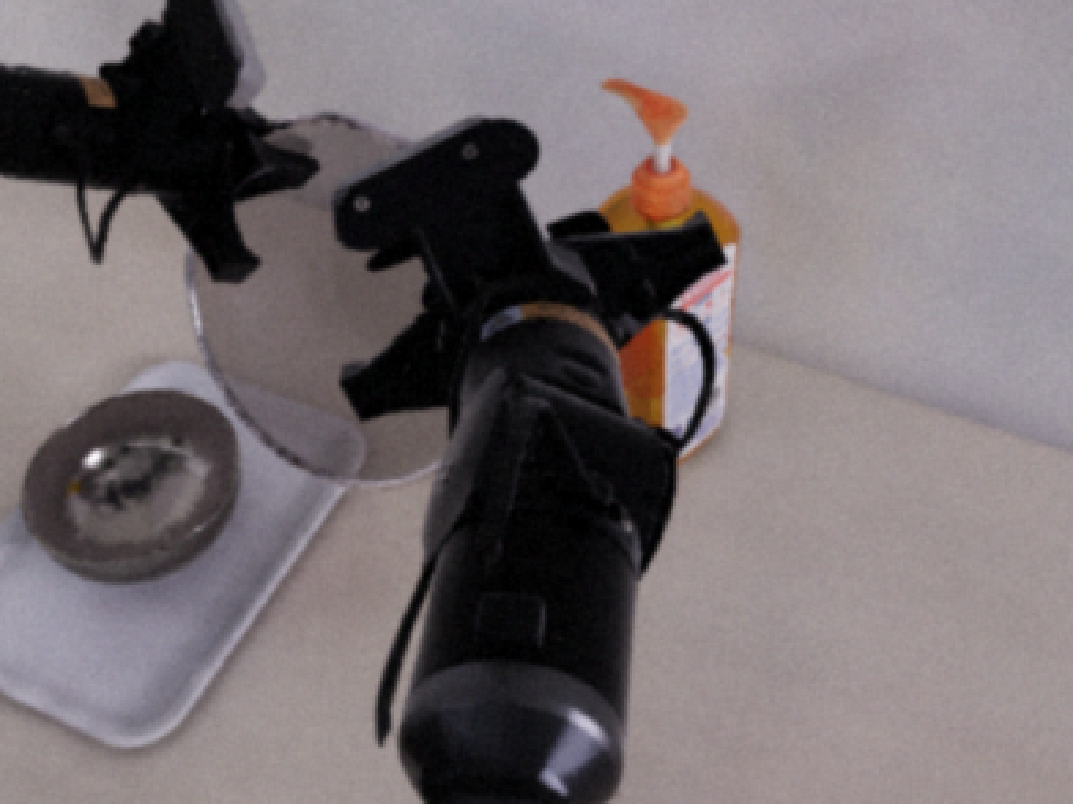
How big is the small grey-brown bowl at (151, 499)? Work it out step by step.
Physical size ~ 14.0 cm
Edge pixels: (22, 486), (240, 486)
Size in the image = 240 - 22 = 218 px
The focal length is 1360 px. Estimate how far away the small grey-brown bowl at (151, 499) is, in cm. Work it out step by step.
Depth = focal length * physical size / size in the image = 1360 * 14.0 / 218 = 87.3 cm
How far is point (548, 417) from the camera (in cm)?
35.6
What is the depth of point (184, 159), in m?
0.710
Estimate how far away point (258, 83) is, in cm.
68.8
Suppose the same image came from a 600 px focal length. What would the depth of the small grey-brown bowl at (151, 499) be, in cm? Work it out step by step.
Depth = focal length * physical size / size in the image = 600 * 14.0 / 218 = 38.5 cm
